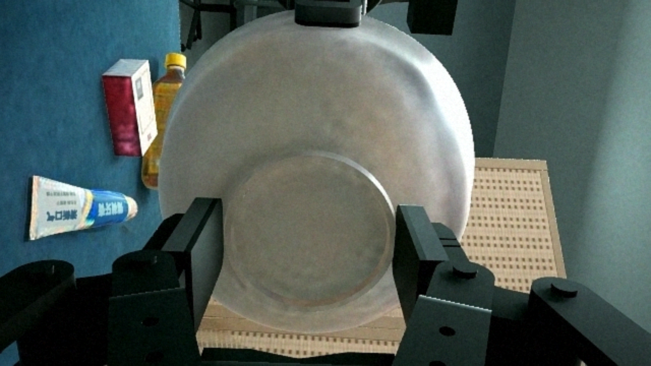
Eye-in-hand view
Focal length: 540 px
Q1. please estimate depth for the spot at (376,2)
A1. 29.6 centimetres

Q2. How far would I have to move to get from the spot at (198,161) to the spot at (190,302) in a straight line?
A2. 5.1 centimetres

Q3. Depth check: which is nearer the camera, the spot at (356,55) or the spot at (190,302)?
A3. the spot at (190,302)

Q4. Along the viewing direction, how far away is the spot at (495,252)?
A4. 153.0 centimetres

